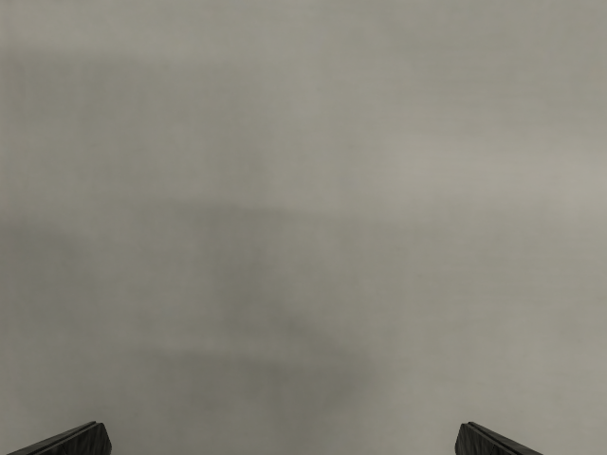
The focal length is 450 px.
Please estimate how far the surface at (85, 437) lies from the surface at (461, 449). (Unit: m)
0.093 m

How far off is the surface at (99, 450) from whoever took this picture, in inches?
4.4 in

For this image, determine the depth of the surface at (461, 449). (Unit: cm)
11.4 cm

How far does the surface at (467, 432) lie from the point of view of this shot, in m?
0.110 m

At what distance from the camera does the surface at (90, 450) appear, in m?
0.108 m

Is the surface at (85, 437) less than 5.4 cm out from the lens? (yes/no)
no

